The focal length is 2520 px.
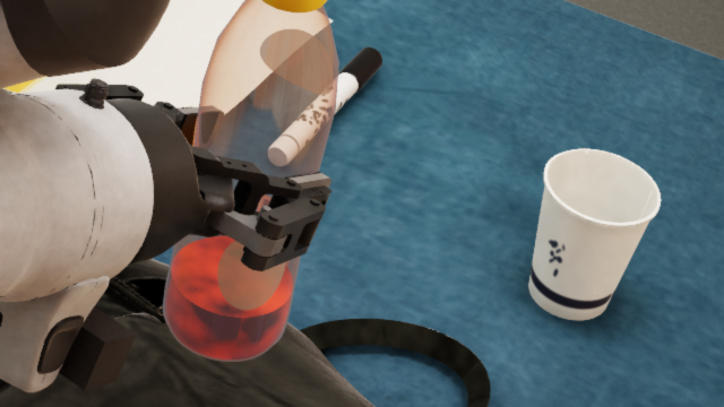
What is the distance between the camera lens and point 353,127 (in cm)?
170.5

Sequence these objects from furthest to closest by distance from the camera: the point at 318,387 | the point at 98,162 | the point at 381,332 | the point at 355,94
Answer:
the point at 355,94, the point at 381,332, the point at 318,387, the point at 98,162

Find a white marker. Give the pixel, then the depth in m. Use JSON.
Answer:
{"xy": [361, 72], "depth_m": 1.725}

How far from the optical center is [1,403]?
1.352 meters

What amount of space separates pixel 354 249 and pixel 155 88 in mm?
176

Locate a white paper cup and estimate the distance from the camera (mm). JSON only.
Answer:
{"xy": [577, 205], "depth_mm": 1606}

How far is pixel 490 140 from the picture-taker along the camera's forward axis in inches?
67.82

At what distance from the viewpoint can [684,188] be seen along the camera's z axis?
5.652 feet

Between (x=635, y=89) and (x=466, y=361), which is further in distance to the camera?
(x=635, y=89)

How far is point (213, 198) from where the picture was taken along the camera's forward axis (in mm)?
1143

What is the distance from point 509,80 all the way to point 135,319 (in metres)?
0.463

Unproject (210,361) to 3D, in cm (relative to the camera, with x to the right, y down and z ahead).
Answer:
(-8.5, 8.9, 141.6)

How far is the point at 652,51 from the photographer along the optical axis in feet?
6.048

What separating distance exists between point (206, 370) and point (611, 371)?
0.945ft

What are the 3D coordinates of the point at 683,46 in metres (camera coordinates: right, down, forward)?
(0.237, -0.115, 1.856)

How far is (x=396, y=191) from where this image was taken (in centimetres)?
166.0

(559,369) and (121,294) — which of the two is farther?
(559,369)

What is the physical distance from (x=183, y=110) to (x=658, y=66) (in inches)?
26.30

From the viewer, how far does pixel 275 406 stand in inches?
55.17
